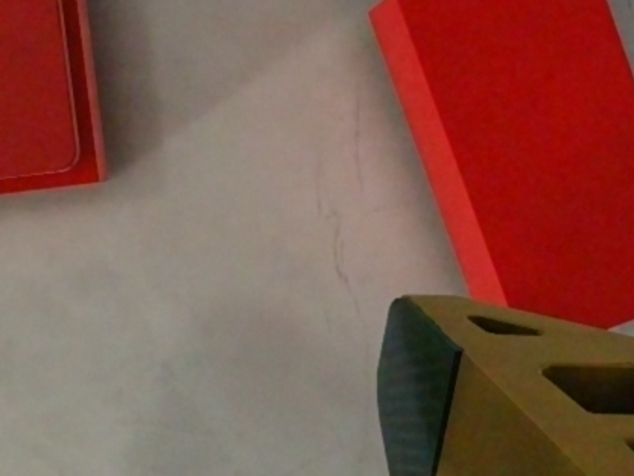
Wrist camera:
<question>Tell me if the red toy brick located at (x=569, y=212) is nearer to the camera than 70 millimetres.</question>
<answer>No.</answer>
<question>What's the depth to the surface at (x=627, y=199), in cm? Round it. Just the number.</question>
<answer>15</answer>
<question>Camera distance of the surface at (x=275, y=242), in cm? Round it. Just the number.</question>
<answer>16</answer>
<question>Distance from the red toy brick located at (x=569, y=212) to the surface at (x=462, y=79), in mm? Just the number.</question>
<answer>28</answer>
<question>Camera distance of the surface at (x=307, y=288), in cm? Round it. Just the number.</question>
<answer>17</answer>
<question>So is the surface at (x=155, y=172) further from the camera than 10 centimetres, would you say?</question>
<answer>Yes.</answer>
